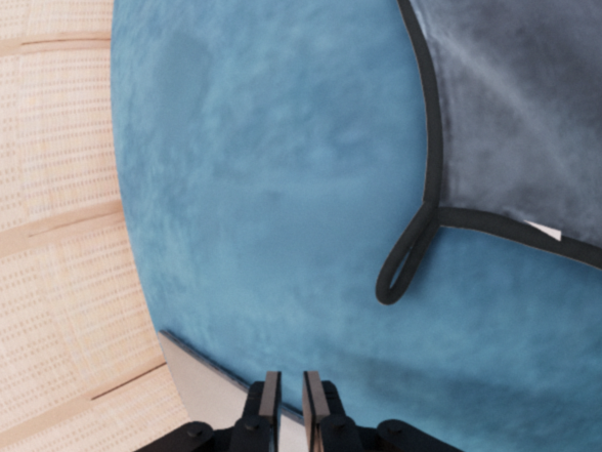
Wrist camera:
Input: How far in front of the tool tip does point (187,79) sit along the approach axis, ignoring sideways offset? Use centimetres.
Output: 8.0 cm
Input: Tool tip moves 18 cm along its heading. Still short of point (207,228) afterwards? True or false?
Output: false
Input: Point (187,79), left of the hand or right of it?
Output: left
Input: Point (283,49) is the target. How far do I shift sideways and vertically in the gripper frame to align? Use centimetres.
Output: 0.5 cm to the left, 17.2 cm up
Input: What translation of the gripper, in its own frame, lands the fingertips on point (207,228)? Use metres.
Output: 0.063 m to the left, 0.076 m up, 0.101 m forward
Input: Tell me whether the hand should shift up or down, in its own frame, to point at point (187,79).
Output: up
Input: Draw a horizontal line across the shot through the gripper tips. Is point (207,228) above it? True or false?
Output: true
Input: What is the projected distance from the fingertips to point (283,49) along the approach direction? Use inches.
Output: 0.8 in
